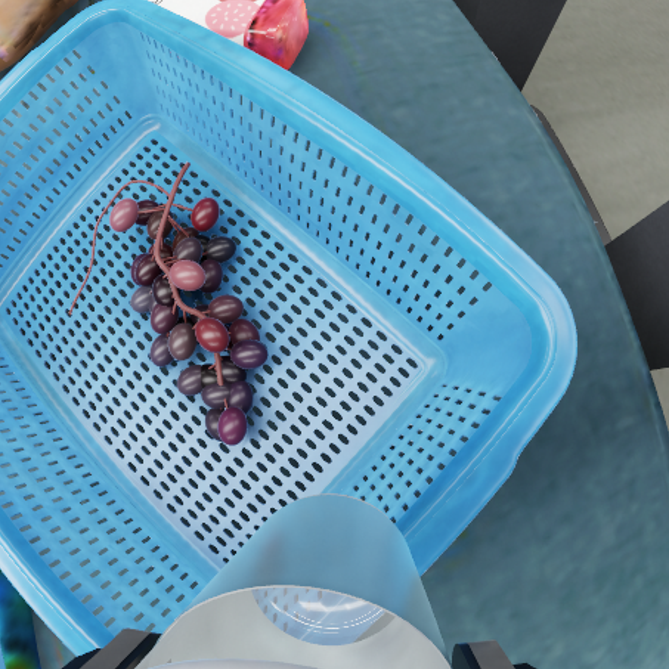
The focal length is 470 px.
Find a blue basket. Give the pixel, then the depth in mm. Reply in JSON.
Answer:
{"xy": [514, 340], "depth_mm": 194}

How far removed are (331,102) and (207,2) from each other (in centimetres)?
18.3

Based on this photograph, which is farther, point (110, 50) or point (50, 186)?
point (50, 186)

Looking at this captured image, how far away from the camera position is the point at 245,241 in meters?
0.285

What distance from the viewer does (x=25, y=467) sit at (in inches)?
8.30

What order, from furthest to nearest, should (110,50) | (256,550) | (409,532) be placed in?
(110,50)
(409,532)
(256,550)

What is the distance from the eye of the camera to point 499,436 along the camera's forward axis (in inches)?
6.55

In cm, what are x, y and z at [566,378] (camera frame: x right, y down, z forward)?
(9.2, 1.6, 16.9)

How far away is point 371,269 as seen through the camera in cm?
25.1

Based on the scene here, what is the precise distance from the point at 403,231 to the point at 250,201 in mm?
126

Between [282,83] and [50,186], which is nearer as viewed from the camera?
[282,83]

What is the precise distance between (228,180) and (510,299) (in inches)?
7.83

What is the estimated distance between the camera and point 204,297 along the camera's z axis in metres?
0.280

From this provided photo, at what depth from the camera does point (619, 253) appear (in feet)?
1.346

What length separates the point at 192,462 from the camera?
26.2 cm

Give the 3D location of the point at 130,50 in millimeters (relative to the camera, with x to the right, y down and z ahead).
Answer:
(-133, -187, 247)

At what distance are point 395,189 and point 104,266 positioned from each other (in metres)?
0.206

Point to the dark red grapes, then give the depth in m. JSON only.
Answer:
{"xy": [223, 380], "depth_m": 0.256}

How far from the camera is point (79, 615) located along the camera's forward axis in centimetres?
16.1
